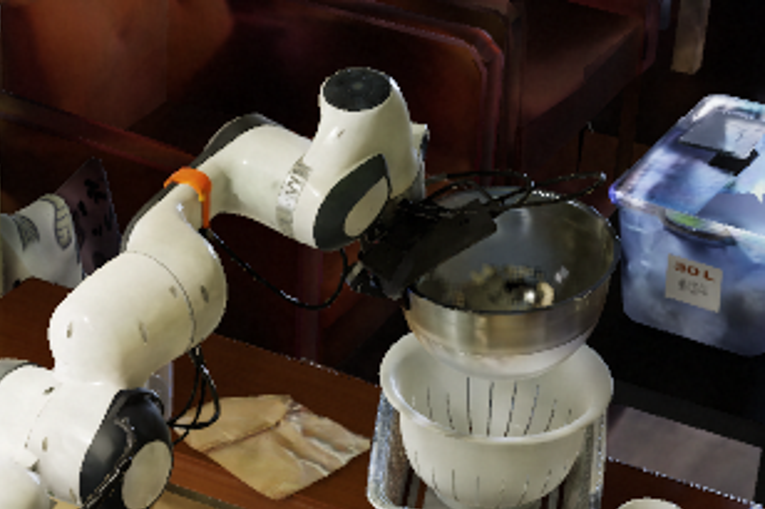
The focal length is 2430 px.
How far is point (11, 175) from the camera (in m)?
4.510
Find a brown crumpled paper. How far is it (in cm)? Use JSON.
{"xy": [269, 435], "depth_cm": 299.3}
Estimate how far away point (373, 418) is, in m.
3.025
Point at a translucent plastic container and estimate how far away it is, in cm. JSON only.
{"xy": [684, 279], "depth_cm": 423.6}
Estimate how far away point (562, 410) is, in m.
2.893
